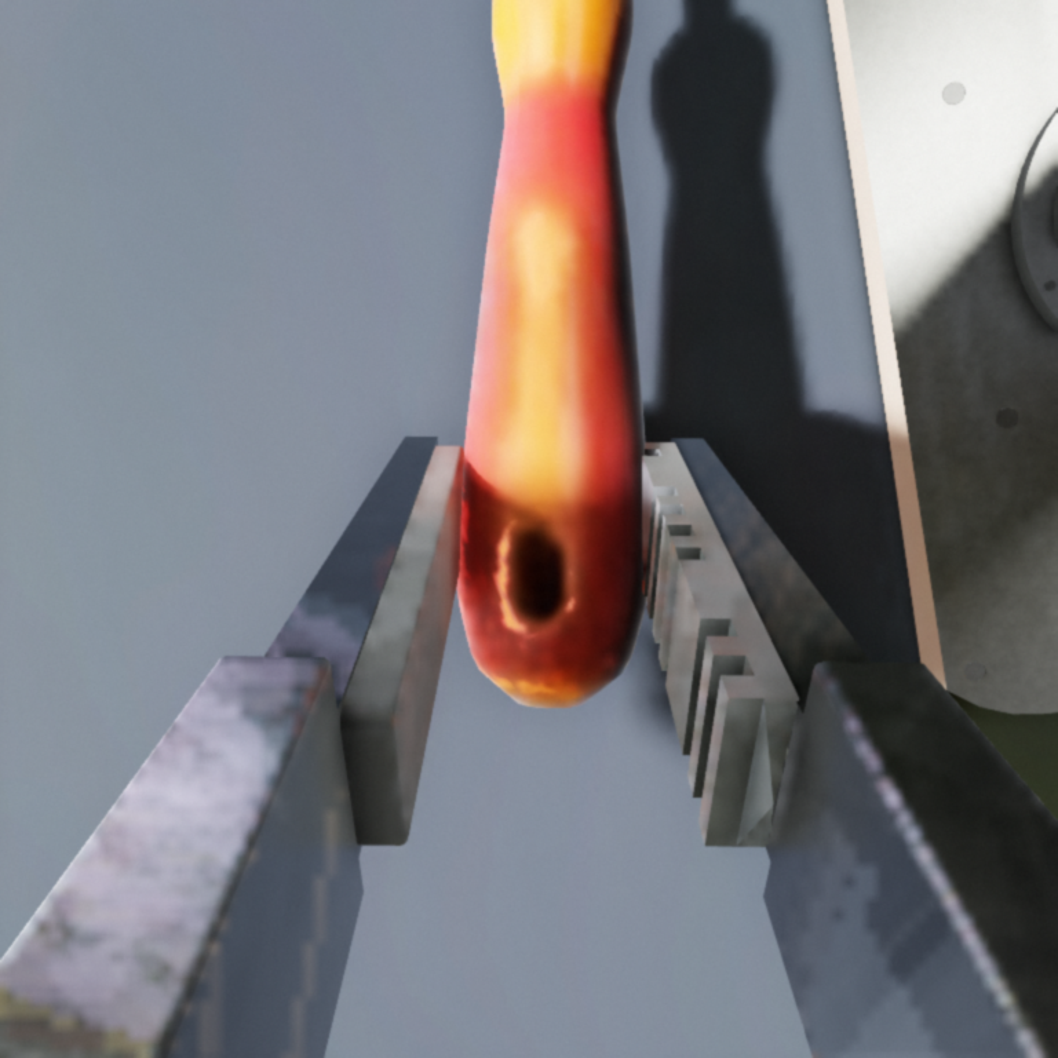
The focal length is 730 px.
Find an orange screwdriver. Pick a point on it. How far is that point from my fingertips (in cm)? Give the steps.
Where the fingertips would meet: at (553, 490), depth ≈ 8.2 cm
Orange screwdriver: at (524, 522), depth ≈ 7.0 cm
Forward = object depth - fingertip depth = 7.0 - 8.2 = -1.2 cm
Right of the fingertips ≈ -0.3 cm
Down from the fingertips ≈ 0.4 cm
Total distance = √(forward² + right² + down²) = √((-1.2)² + (-0.3)² + 0.4²) = 1.3 cm
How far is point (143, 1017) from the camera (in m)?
0.02
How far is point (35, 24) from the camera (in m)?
0.13
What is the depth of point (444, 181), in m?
0.12
